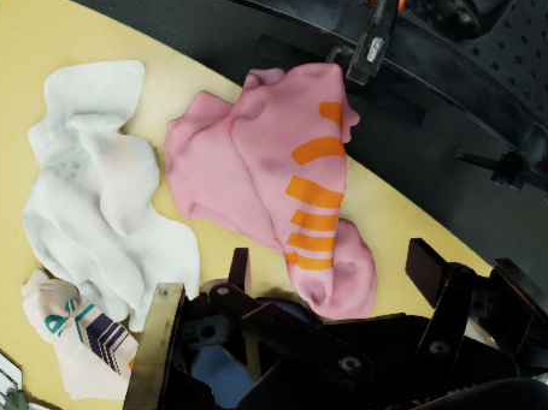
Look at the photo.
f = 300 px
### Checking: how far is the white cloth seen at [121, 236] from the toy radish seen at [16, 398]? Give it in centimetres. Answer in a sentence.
Taking depth into account, the white cloth seen at [121, 236] and the toy radish seen at [16, 398] are 57.6 cm apart.

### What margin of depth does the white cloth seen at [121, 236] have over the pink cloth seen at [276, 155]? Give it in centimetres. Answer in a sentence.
The white cloth seen at [121, 236] sits deeper in the scene than the pink cloth seen at [276, 155], by 6.5 cm.

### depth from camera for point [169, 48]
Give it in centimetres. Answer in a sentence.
Seen from the camera, point [169, 48] lies at a depth of 24.4 cm.

